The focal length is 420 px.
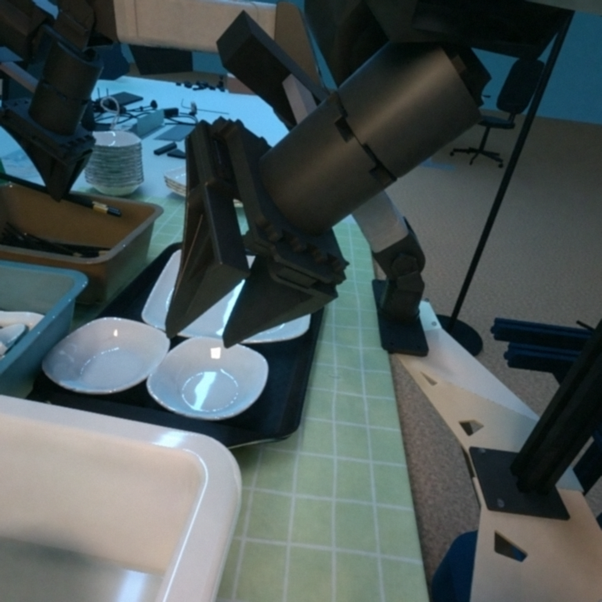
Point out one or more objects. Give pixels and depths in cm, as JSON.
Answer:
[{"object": "white deeper dish", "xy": [208, 393], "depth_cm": 49.4}]

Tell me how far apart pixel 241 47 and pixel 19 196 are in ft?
2.256

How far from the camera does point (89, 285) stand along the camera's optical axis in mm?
593

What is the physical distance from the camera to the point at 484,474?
452 millimetres

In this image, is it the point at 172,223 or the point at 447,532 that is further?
the point at 447,532

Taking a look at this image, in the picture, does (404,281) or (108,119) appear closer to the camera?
(404,281)

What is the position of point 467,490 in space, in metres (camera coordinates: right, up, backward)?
(0.511, -0.581, -1.288)

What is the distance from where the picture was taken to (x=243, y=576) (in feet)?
1.125

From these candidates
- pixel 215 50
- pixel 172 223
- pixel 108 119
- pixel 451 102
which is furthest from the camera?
pixel 108 119

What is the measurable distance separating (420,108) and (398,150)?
2.0 cm

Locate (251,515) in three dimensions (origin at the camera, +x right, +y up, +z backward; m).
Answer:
(-0.046, -0.197, -0.386)

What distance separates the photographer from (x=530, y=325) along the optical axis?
74.7 cm

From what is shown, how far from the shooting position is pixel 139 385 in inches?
19.58

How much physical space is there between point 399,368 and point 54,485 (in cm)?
154.9

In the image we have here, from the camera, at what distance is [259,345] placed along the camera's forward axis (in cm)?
58.3

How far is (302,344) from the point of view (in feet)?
1.952

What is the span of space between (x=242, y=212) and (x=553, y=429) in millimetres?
773

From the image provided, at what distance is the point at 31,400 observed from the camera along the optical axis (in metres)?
0.467
